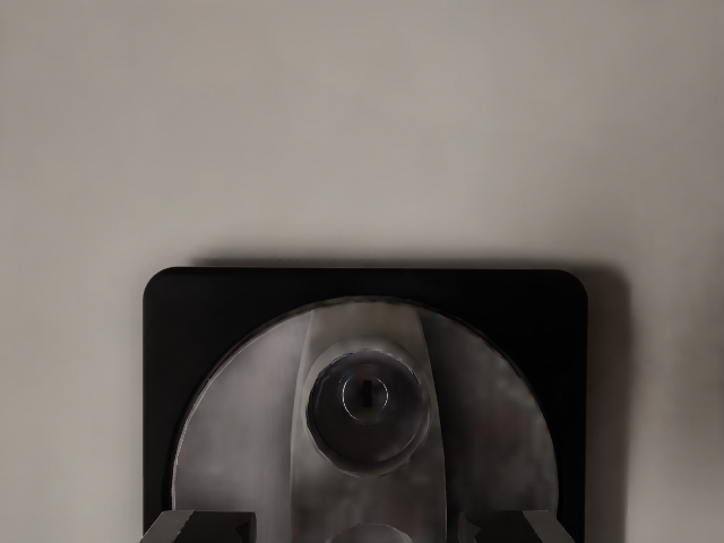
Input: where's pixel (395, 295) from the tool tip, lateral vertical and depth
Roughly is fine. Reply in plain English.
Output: 0.01 m right, 0.04 m up and 0.01 m forward in the gripper frame.
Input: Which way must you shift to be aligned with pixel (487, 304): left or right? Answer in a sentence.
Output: I'd say right.
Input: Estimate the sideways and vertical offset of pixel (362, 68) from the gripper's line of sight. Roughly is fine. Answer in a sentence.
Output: Move the gripper 0.00 m right and 0.09 m up.
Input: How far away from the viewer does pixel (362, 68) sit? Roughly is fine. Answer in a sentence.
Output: I'd estimate 0.10 m.
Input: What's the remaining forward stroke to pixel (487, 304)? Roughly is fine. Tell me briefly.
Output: About 0.01 m.
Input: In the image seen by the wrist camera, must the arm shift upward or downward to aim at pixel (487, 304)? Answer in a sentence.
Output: The answer is up.
